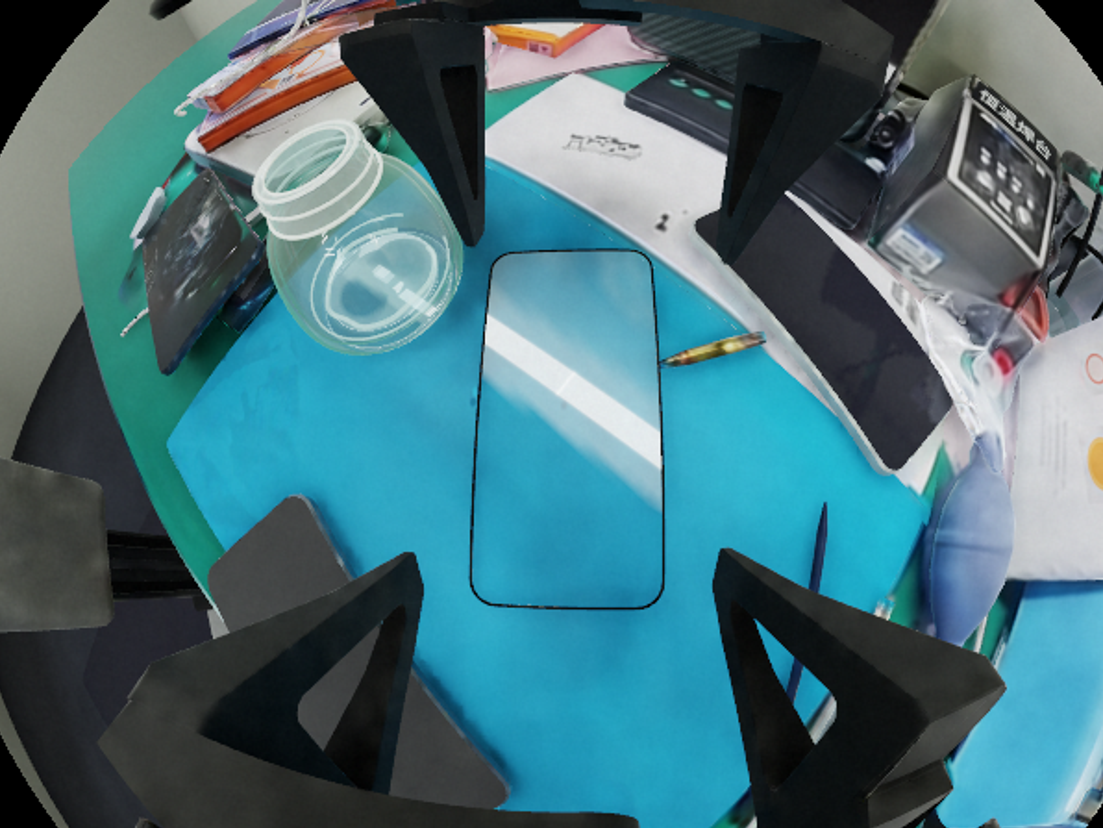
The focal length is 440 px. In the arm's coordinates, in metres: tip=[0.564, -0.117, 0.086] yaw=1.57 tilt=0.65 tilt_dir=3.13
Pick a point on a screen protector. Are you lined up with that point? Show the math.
Screen protector: pixel (570, 545)
Where the gripper would land if lowered vertically: (567, 564)
Offset right in the picture ≈ 0.001 m
Offset up in the picture ≈ 0.007 m
Picture right, in the arm's axes = (cos(yaw), sin(yaw)) = (cos(1.57), sin(1.57)) = (0.001, 1.000)
Picture up, in the arm's axes = (-sin(yaw), cos(yaw)) = (-1.000, 0.001)
Move = offset right × picture right + offset up × picture up = 0.001 × (0.001, 1.000) + 0.007 × (-1.000, 0.001) = (-0.007, 0.001) m
Target = tip + move = (0.564, -0.117) + (-0.007, 0.001) = (0.557, -0.116) m
Length of the move = √((-0.007)² + 0.001²) = 0.007 m
Lined up (within 0.02 m)? 0.007 < 0.02, so yes
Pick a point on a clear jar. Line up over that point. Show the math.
Clear jar: pixel (372, 258)
Where the gripper would land if lowered vertically: (567, 564)
Offset right in the picture ≈ -0.063 m
Offset up in the picture ≈ 0.096 m
Picture right, in the arm's axes = (cos(yaw), sin(yaw)) = (cos(1.57), sin(1.57)) = (0.001, 1.000)
Picture up, in the arm's axes = (-sin(yaw), cos(yaw)) = (-1.000, 0.001)
Move = offset right × picture right + offset up × picture up = -0.063 × (0.001, 1.000) + 0.096 × (-1.000, 0.001) = (-0.096, -0.063) m
Target = tip + move = (0.564, -0.117) + (-0.096, -0.063) = (0.468, -0.180) m
Length of the move = √((-0.096)² + (-0.063)²) = 0.115 m
Lined up before the move (within 0.02 m)? 0.115 ≥ 0.02, so no
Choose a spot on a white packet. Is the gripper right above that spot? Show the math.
White packet: pixel (1059, 462)
Where the gripper would land if lowered vertically: (567, 564)
Offset right in the picture ≈ 0.272 m
Offset up in the picture ≈ 0.025 m
Picture right, in the arm's axes = (cos(yaw), sin(yaw)) = (cos(1.57), sin(1.57)) = (0.001, 1.000)
Picture up, in the arm's axes = (-sin(yaw), cos(yaw)) = (-1.000, 0.001)
Move = offset right × picture right + offset up × picture up = 0.272 × (0.001, 1.000) + 0.025 × (-1.000, 0.001) = (-0.025, 0.272) m
Target = tip + move = (0.564, -0.117) + (-0.025, 0.272) = (0.539, 0.155) m
Length of the move = √((-0.025)² + 0.272²) = 0.273 m
Lined up (within 0.02 m)? 0.273 ≥ 0.02, so no
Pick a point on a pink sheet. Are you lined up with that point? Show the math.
Pink sheet: pixel (619, 39)
Where the gripper would land if lowered vertically: (567, 564)
Offset right in the picture ≈ 0.042 m
Offset up in the picture ≈ 0.363 m
Picture right, in the arm's axes = (cos(yaw), sin(yaw)) = (cos(1.57), sin(1.57)) = (0.001, 1.000)
Picture up, in the arm's axes = (-sin(yaw), cos(yaw)) = (-1.000, 0.001)
Move = offset right × picture right + offset up × picture up = 0.042 × (0.001, 1.000) + 0.363 × (-1.000, 0.001) = (-0.363, 0.042) m
Target = tip + move = (0.564, -0.117) + (-0.363, 0.042) = (0.201, -0.075) m
Length of the move = √((-0.363)² + 0.042²) = 0.365 m
Lined up (within 0.02 m)? 0.365 ≥ 0.02, so no
